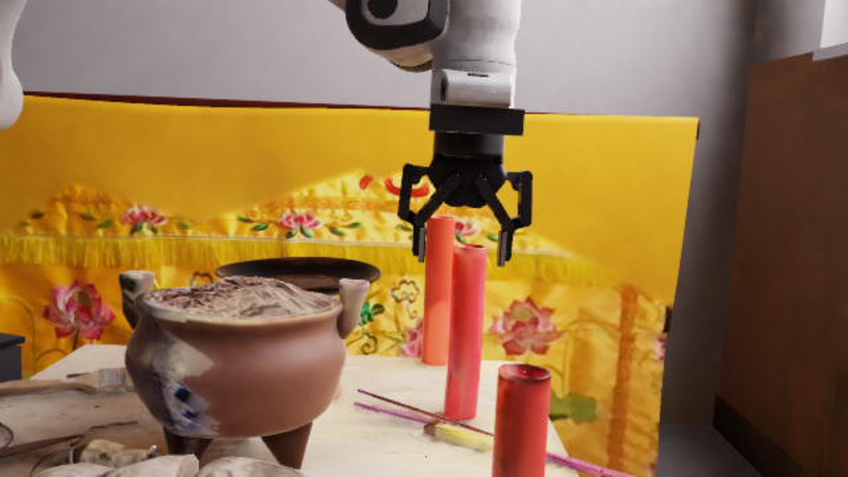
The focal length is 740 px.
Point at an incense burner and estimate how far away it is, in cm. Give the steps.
Location: (270, 380)
Endpoints: (126, 366), (341, 375)
Span in pixels = √((341 - 126)² + (375 - 366)²) = 215 px
True span ≈ 17.6 cm
Distance = focal length · true span / span in pixels = 740 · 17.6 / 215 = 60.6 cm
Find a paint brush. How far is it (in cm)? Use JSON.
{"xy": [92, 380], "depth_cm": 83.5}
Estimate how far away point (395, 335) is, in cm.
129.9
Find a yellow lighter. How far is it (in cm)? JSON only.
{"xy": [452, 431], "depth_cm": 74.1}
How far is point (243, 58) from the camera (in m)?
2.008
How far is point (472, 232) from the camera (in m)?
1.270
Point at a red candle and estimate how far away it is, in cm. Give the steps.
Location: (463, 290)
Endpoints: (460, 419), (470, 243)
Span in pixels = √((470 - 460)² + (419 - 243)²) = 176 px
True span ≈ 19.1 cm
Distance = focal length · true span / span in pixels = 740 · 19.1 / 176 = 80.3 cm
